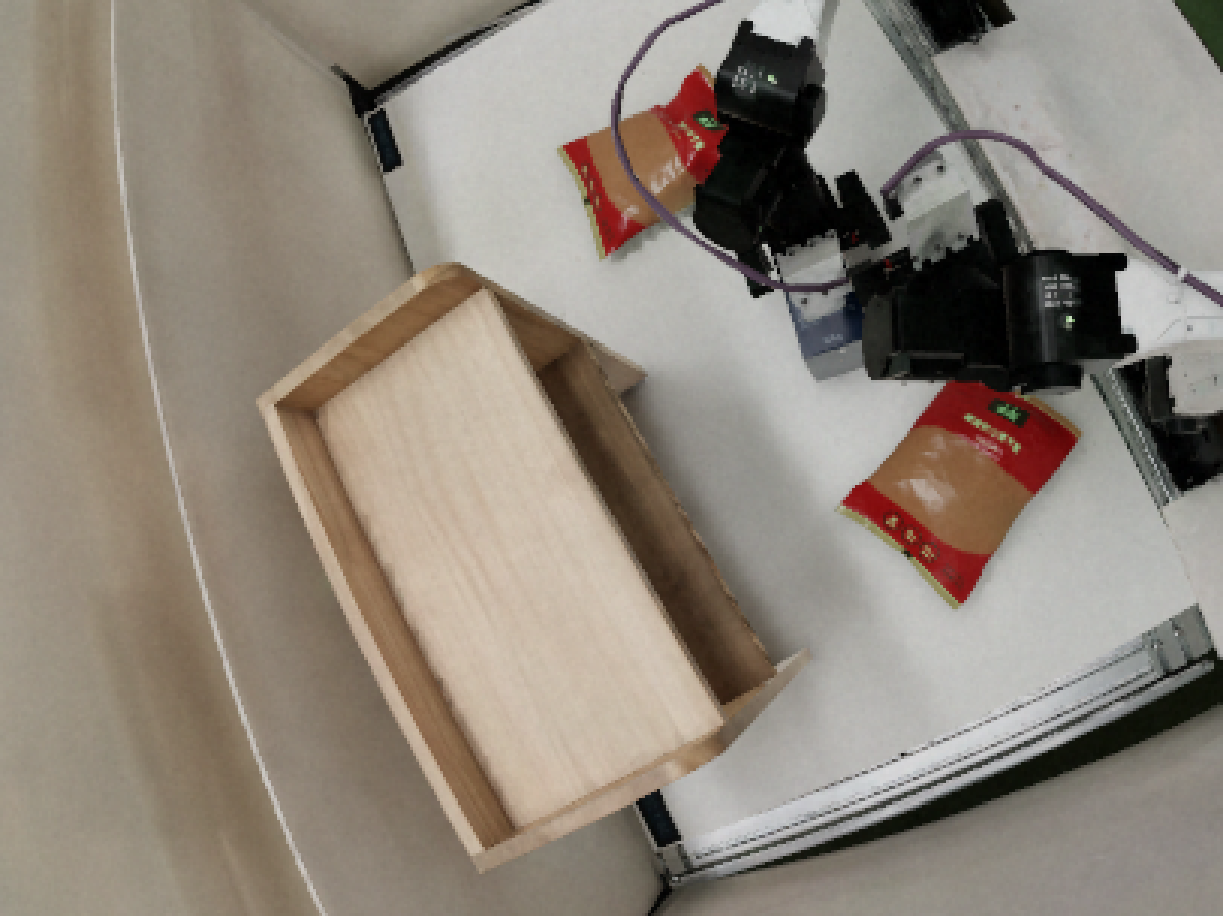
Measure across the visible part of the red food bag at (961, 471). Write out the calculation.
Real span ≈ 15.2 cm
Edge pixels: (910, 430), (1016, 517)
Apparent span = √((1016 - 910)² + (517 - 430)²) = 137 px
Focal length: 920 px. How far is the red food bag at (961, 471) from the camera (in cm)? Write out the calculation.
Depth = focal length · real span / apparent span = 920 · 15.2 / 137 = 102.1 cm
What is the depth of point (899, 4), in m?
1.131
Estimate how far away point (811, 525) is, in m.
1.037
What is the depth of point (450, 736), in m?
0.622
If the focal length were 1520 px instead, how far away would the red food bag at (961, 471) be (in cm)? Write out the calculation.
Depth = focal length · real span / apparent span = 1520 · 15.2 / 137 = 168.6 cm
